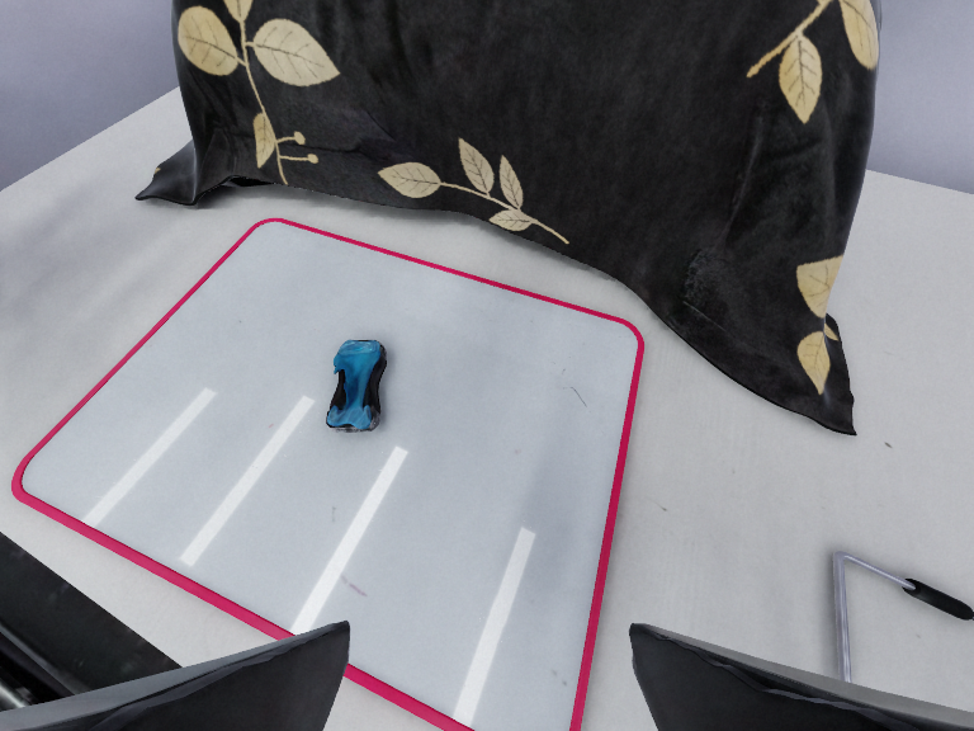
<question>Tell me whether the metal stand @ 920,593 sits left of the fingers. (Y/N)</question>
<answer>N</answer>
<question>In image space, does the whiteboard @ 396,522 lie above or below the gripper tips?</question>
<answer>above</answer>
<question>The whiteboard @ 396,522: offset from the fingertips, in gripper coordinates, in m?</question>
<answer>0.062m to the left, 0.054m down, 0.112m forward</answer>
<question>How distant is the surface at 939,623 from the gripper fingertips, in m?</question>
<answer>0.313m</answer>
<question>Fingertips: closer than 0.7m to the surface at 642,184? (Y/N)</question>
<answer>Y</answer>
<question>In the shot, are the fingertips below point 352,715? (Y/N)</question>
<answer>N</answer>
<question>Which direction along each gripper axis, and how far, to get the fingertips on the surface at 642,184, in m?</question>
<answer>0.117m to the right, 0.185m up, 0.165m forward</answer>
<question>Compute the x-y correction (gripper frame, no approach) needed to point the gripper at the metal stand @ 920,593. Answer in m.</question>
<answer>0.268m to the right, 0.084m down</answer>
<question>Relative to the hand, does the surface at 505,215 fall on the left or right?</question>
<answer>right</answer>
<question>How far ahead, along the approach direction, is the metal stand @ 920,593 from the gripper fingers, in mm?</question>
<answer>87mm</answer>
